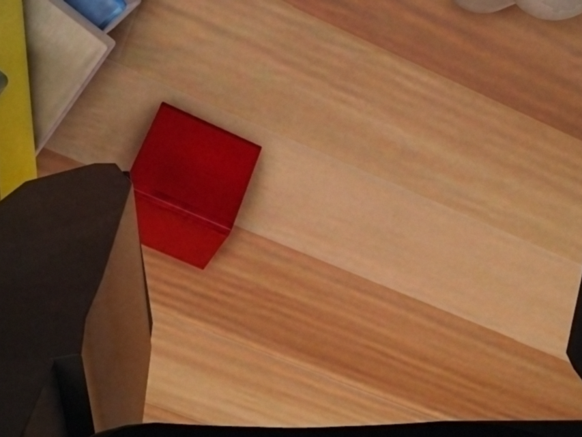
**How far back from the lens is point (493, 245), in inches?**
8.9 inches.

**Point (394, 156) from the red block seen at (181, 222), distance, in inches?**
2.4 inches.

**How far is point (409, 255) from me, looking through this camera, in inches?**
8.9 inches.

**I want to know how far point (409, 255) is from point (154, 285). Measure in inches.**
2.8 inches.

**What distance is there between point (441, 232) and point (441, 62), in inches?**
1.9 inches.

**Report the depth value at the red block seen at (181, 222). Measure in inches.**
7.9 inches.

